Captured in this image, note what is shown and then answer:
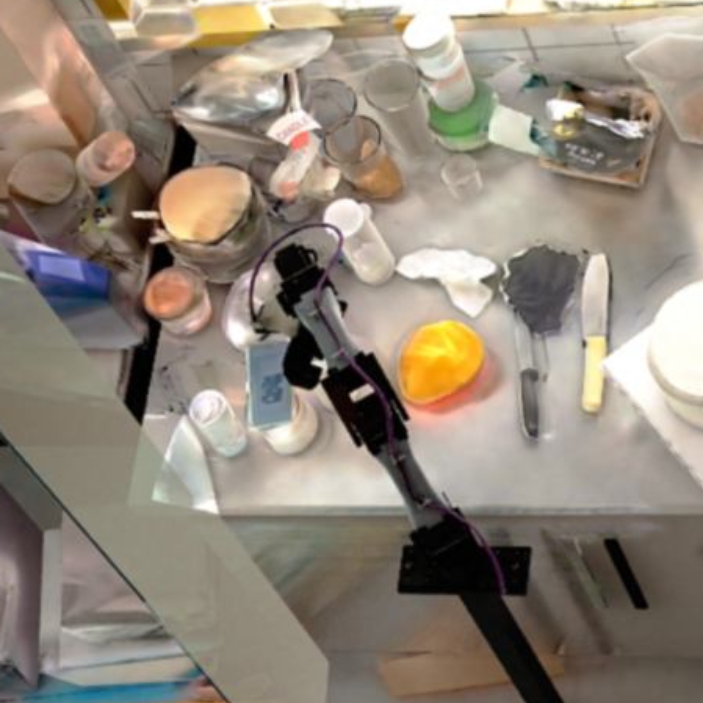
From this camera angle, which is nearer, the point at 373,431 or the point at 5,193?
the point at 373,431

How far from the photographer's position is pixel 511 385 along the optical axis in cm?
447.6

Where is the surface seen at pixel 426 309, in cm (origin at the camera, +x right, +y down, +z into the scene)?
(12.6, -7.1, 459.5)

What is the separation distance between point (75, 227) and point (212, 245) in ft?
1.060

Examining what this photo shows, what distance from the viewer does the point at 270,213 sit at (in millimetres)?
4784

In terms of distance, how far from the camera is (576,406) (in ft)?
14.508

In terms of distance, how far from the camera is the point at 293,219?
15.595ft

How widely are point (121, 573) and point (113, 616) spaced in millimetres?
813

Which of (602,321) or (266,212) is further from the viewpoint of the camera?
(266,212)

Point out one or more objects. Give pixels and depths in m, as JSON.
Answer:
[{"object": "tall translucent jar", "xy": [362, 245], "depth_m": 4.543}, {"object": "yellow-orange dome", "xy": [453, 349], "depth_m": 4.474}, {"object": "yellow-handled knife", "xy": [594, 332], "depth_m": 4.470}]

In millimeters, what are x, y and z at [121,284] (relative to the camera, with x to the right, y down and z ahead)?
(-396, -116, 4694)

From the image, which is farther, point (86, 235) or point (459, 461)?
point (86, 235)

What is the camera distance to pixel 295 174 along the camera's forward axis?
4675 millimetres

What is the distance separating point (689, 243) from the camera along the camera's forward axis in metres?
4.511

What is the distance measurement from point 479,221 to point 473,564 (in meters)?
0.670

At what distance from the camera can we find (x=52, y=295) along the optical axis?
466.3 centimetres

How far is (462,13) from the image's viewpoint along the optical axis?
180.71 inches

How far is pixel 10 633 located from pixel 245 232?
1.023 metres
